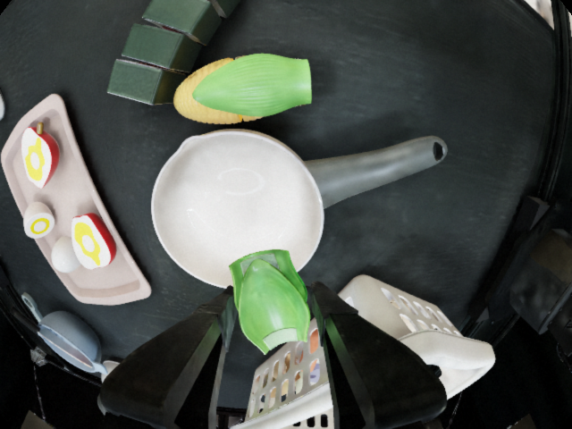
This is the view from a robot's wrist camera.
(1) What left/right and up/down correction puts the pan at (x=244, y=186) dead ahead of the jaws?
Solution: 0.9 inches to the left, then 1.1 inches up
(2) How far must I push the gripper forward so the fingertips line up with the pan at (x=244, y=186)?
Solution: 2.9 inches
(3) Would the toy apple at (x=101, y=247) remain out ahead of the end effector after it moves 1 inch forward?
Solution: yep
(4) Relative to the hand, does the toy apple at (x=101, y=247) fall on the left or right?
Solution: left
